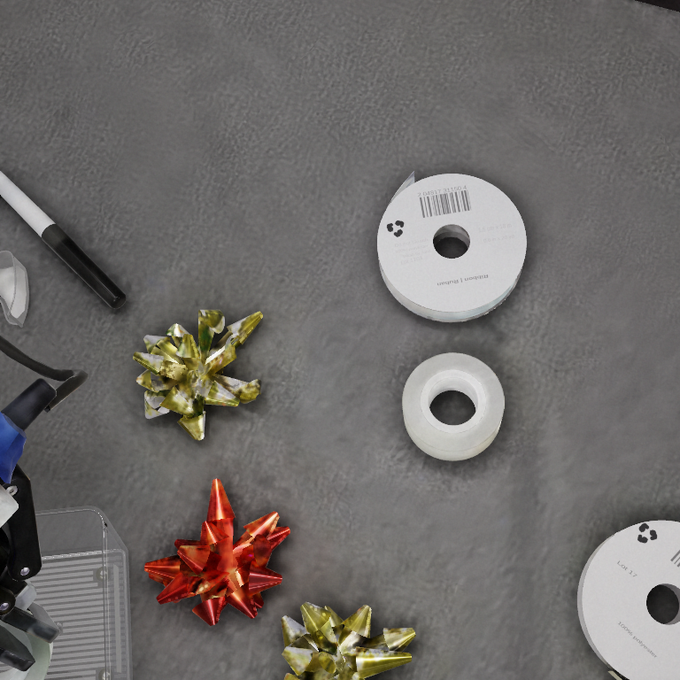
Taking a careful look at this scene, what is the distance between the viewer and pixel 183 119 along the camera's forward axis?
2.173 feet

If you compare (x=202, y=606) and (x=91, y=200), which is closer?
(x=202, y=606)

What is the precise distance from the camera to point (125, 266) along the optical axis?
2.091 ft

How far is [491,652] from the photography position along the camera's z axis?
56.0cm

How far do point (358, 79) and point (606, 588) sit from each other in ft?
1.074

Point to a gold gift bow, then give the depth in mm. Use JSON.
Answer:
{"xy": [308, 657], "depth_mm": 540}

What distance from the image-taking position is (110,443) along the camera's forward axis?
0.607m

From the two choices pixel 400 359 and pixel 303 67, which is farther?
pixel 303 67

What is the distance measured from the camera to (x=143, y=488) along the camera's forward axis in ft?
1.964

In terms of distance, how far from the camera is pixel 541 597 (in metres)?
0.563

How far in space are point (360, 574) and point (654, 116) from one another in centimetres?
31.2

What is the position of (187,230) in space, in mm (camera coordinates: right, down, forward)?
(-89, -64, 640)

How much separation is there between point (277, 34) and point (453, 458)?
285 millimetres

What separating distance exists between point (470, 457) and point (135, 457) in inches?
7.20

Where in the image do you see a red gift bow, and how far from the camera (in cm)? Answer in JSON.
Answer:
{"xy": [241, 566], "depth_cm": 57.3}

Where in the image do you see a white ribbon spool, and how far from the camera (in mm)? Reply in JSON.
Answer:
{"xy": [502, 238], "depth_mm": 602}

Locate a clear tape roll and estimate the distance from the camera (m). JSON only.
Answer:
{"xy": [479, 390], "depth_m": 0.570}

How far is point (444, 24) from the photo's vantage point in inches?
26.24

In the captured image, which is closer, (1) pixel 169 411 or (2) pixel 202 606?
(2) pixel 202 606

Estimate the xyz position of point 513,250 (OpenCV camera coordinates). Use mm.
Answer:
(95, -49, 600)

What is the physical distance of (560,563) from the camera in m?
0.568
